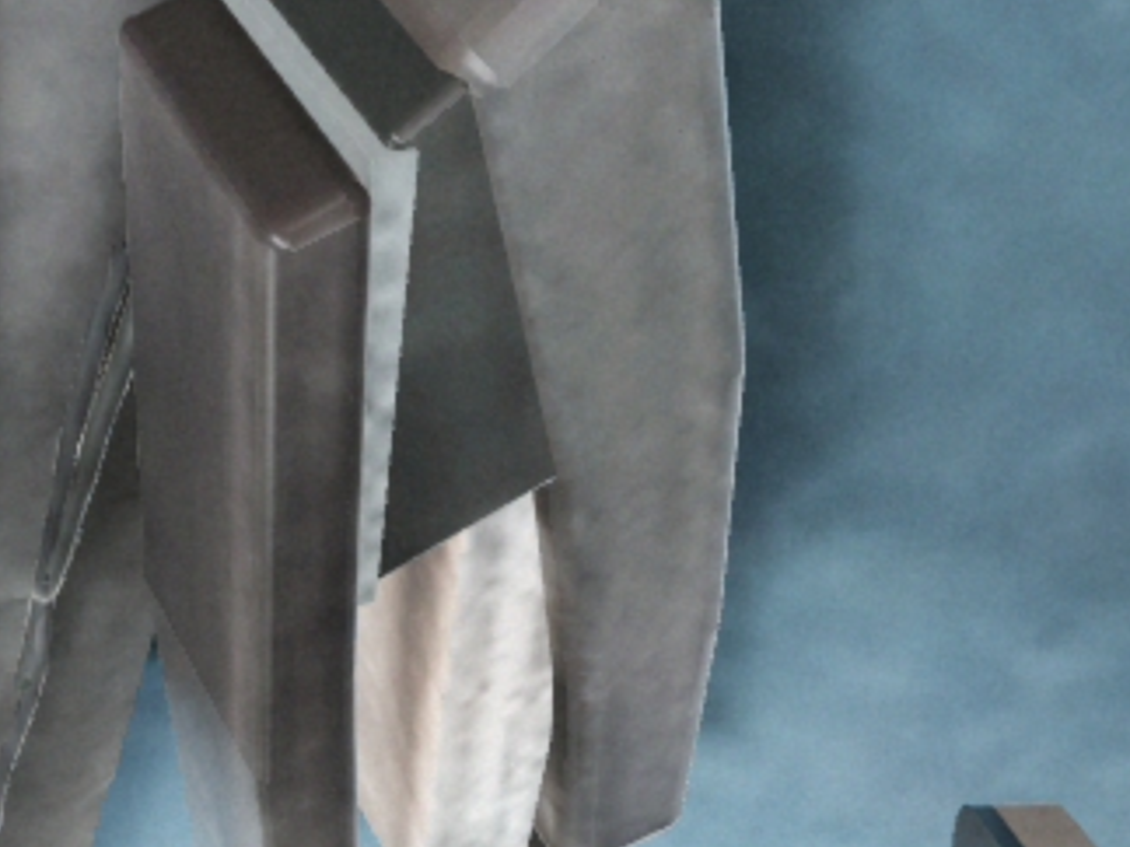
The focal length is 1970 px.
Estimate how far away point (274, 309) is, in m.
0.14
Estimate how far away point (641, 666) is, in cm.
19.5
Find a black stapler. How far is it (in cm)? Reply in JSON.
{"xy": [404, 474], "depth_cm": 15.7}
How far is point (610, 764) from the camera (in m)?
0.21
